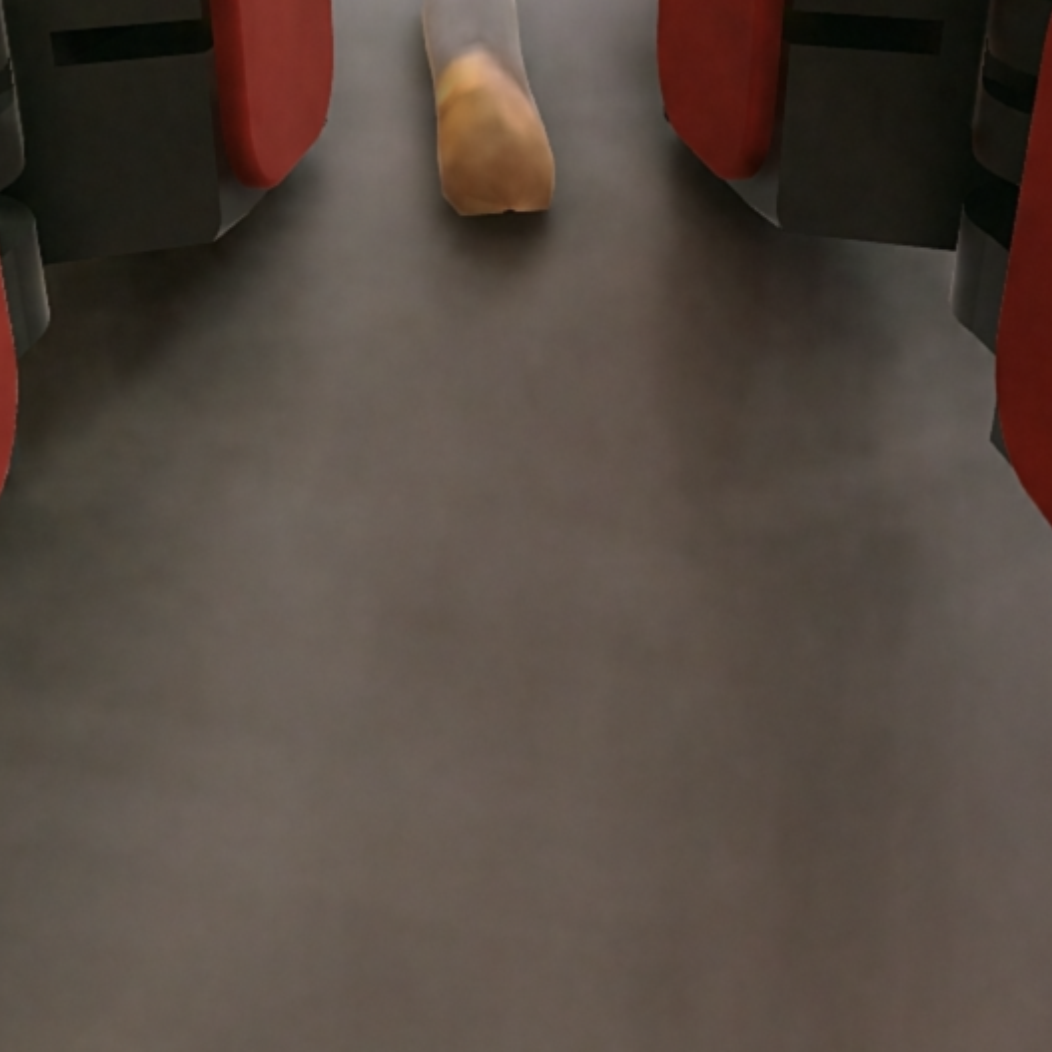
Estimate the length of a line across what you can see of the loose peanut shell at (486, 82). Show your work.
True size: about 1.1 cm
Opposite edges: (433, 89), (526, 77)
Size in the image = sqrt((526 - 433)^2 + (89 - 77)^2) = 94 px
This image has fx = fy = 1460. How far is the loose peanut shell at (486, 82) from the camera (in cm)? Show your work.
Distance from the camera = focal length * true size / size in the image = 1460 * 1.1 / 94 = 17.1 cm
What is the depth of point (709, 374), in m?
0.146
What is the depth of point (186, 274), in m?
0.155
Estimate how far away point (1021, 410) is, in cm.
9.0
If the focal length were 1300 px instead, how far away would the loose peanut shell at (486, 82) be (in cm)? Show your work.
Distance from the camera = focal length * true size / size in the image = 1300 * 1.1 / 94 = 15.2 cm
